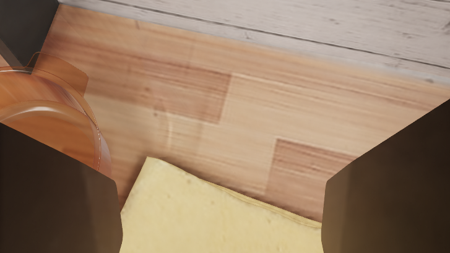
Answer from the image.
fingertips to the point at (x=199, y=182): 6.7 inches
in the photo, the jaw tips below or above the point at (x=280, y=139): below
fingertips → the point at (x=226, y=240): 6.4 inches
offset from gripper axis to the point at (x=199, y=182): left: 0.6 inches, down: 3.7 inches
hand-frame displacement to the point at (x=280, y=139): right: 1.0 inches, down: 3.3 inches, forward: 6.5 inches
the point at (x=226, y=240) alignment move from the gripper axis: left: 0.1 inches, down: 4.4 inches
